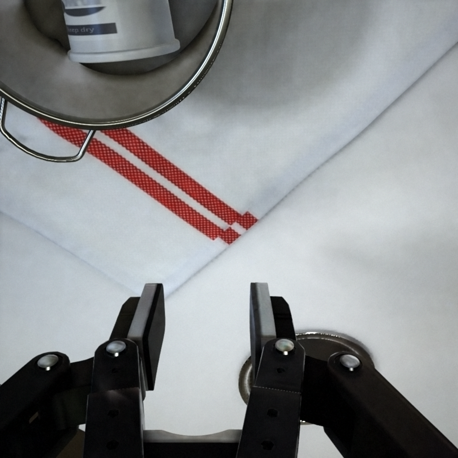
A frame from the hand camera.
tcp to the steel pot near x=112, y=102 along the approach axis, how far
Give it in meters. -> 0.032 meters
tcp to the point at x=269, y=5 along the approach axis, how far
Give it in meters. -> 0.075 meters
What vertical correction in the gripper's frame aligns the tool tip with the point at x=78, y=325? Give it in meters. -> 0.085 meters down
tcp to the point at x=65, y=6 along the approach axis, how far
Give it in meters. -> 0.035 meters
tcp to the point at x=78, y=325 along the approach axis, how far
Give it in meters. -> 0.106 meters
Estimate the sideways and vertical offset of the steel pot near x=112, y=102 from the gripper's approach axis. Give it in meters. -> 0.038 meters left, 0.072 meters up
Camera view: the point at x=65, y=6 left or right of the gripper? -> Left
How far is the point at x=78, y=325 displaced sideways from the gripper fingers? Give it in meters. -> 0.093 meters left
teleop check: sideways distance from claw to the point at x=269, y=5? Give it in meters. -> 0.026 meters right
